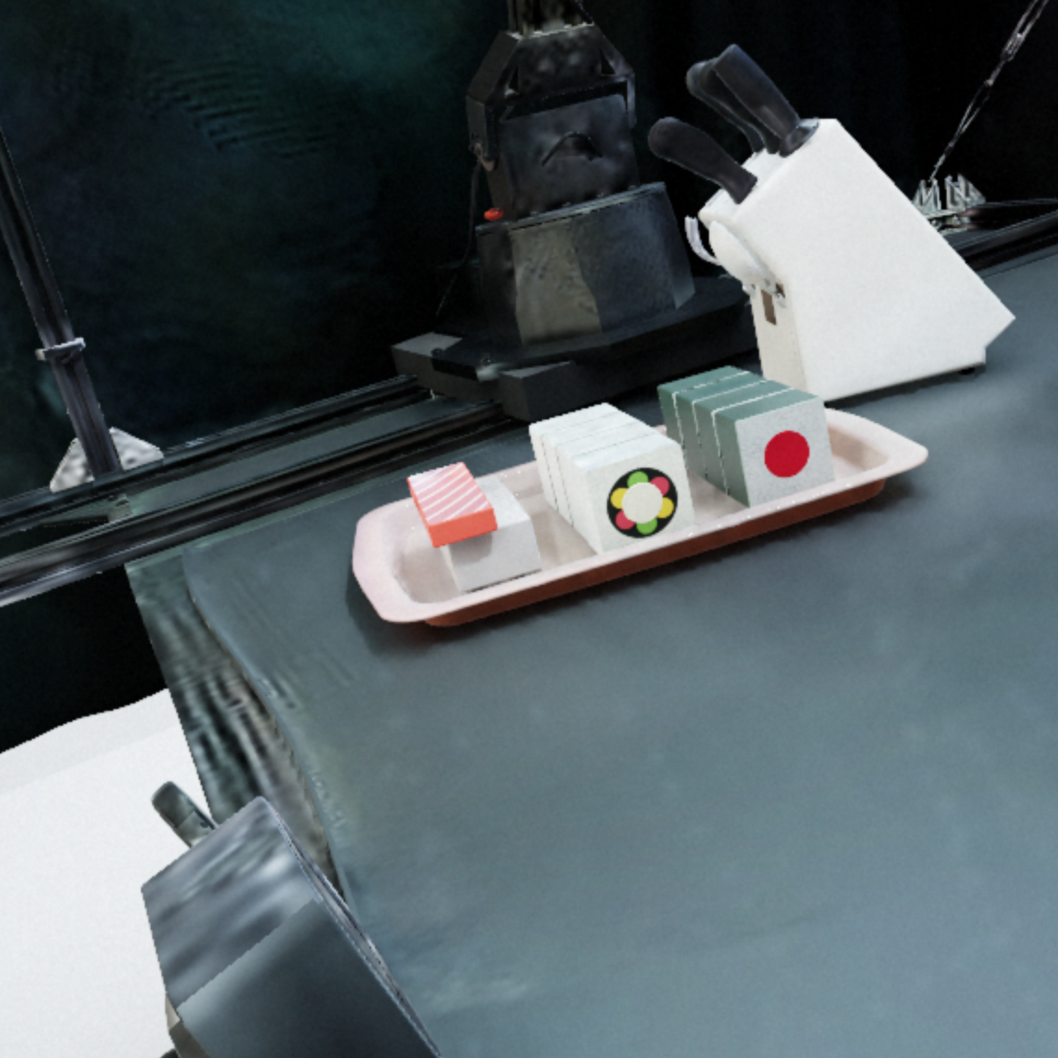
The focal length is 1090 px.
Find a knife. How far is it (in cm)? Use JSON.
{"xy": [676, 145], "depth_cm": 50.3}
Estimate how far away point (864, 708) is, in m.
0.284
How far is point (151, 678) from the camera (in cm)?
81.3
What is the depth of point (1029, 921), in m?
0.204
